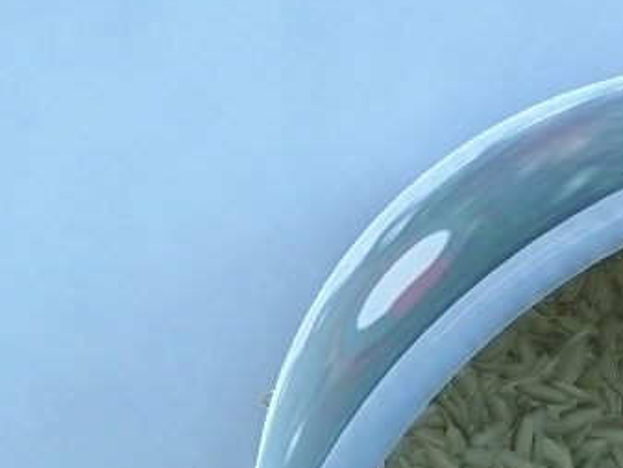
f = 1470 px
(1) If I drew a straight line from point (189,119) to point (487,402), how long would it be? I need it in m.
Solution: 0.069
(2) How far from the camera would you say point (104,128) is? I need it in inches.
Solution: 9.3
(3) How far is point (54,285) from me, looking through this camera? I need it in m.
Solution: 0.242
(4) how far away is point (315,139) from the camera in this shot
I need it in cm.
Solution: 23.8
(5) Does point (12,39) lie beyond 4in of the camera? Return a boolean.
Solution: True
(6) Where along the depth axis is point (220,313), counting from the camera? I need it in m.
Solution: 0.244
